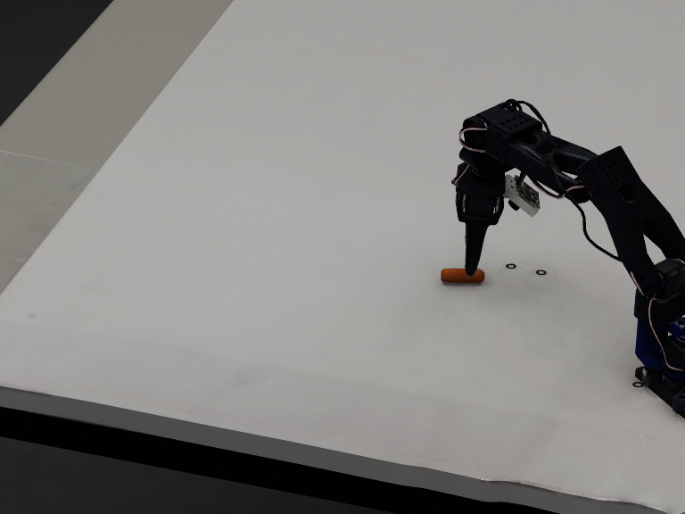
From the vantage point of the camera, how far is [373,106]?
3762mm

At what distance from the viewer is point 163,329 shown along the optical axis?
3.31 m

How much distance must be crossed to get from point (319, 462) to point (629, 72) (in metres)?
0.90

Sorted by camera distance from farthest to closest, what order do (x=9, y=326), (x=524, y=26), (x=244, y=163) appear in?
(x=524, y=26) → (x=244, y=163) → (x=9, y=326)

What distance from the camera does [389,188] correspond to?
3589mm

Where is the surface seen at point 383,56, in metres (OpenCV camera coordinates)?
(0.048, -0.234, 3.876)

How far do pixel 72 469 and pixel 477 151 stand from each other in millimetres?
1638

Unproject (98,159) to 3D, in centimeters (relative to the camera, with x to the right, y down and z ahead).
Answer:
(-26.8, -10.7, 363.2)

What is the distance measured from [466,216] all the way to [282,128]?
433 millimetres

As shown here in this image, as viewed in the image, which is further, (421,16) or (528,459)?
(421,16)

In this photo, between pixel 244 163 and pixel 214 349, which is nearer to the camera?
pixel 214 349

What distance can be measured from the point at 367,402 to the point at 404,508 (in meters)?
0.11

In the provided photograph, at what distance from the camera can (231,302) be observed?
11.038 feet

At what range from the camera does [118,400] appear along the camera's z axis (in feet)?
10.48

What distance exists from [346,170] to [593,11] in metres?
0.52

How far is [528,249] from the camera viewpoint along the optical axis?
136.96 inches

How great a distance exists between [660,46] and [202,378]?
0.93 meters

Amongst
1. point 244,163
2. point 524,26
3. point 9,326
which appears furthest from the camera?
point 524,26

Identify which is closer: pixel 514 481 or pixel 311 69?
pixel 514 481

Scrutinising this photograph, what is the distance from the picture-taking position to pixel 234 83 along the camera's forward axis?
149.77 inches

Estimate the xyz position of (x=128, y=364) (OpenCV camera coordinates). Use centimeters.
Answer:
(-21.0, 10.6, 325.3)

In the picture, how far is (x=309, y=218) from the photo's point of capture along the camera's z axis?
3.53 metres

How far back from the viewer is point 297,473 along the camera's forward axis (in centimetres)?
320.0
